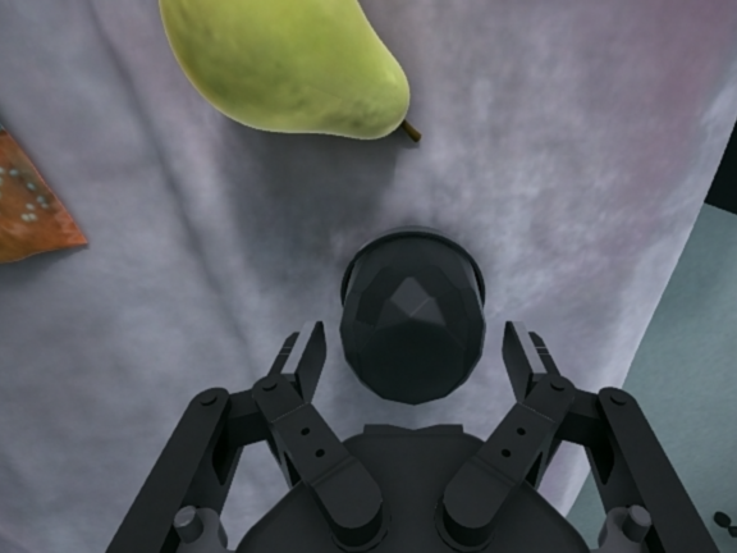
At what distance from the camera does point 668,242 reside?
18.0 centimetres

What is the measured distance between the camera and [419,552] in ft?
0.26

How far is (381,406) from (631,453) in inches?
7.35

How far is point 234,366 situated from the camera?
0.841 ft

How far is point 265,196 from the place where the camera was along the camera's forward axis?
20.1cm

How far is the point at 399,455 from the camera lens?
3.97 inches

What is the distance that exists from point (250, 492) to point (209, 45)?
0.34 meters

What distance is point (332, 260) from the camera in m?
0.21

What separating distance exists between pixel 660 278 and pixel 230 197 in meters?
0.25

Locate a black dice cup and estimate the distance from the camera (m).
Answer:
[433, 289], 0.148 m

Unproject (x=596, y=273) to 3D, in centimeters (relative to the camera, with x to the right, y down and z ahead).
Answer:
(13.6, -0.2, 19.2)

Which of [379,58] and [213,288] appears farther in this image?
[213,288]

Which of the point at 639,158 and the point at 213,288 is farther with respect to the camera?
the point at 213,288

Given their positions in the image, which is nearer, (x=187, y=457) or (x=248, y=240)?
(x=187, y=457)

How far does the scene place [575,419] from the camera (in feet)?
0.37

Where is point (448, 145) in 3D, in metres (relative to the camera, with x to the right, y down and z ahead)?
(0.042, -0.067, 0.176)

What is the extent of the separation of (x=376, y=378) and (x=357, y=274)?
2.03 inches

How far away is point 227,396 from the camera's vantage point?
128 millimetres
